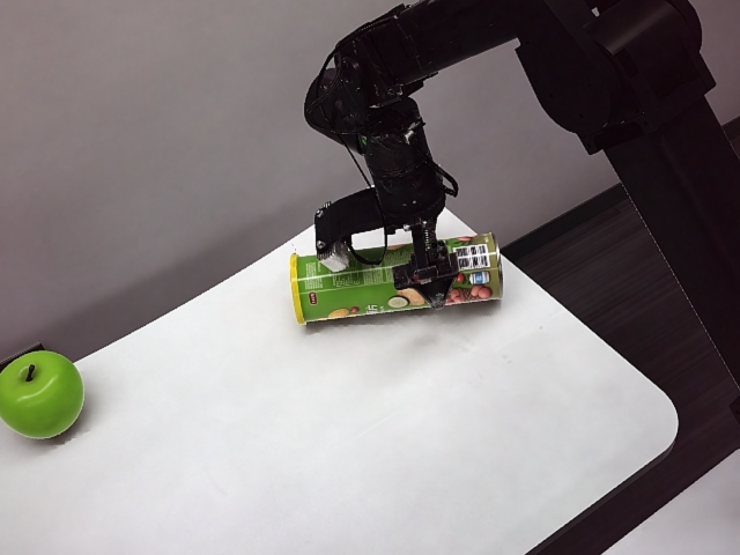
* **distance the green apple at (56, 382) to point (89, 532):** 0.14 m
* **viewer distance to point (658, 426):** 0.79 m
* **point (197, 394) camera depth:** 0.88 m
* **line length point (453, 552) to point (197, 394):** 0.30 m
